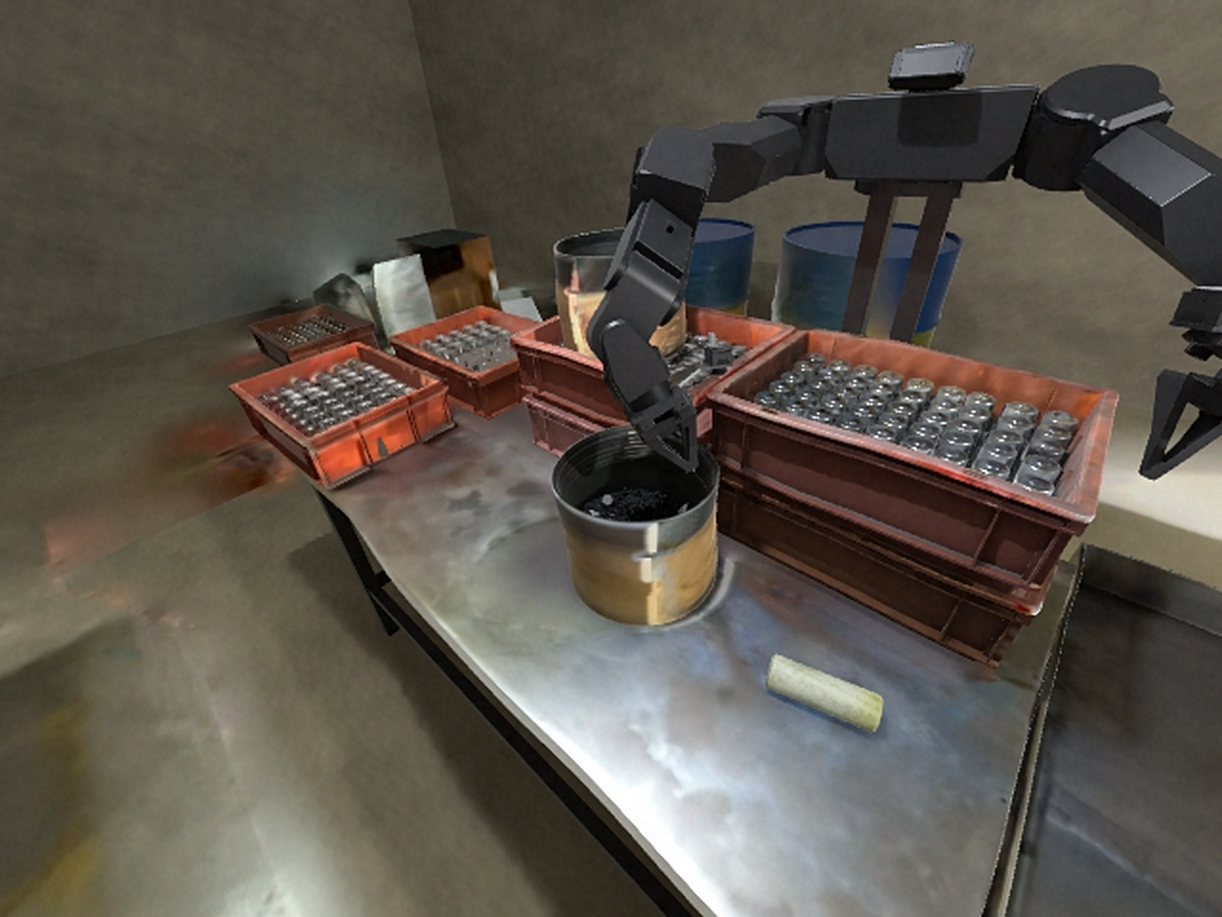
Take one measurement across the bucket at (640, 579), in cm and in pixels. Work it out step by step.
Physical size ≈ 20.0 cm
Edge pixels: (561, 525), (716, 525)
Size in the image = 716 − 561 = 155 px
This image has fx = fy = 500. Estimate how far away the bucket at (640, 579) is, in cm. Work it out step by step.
Distance from the camera = focal length × physical size / size in the image = 500 × 20.0 / 155 = 64.5 cm
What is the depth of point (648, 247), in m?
0.530
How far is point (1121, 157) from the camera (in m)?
0.622
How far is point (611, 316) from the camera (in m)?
0.513
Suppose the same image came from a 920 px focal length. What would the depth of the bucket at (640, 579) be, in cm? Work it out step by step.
Distance from the camera = focal length × physical size / size in the image = 920 × 20.0 / 155 = 118.7 cm
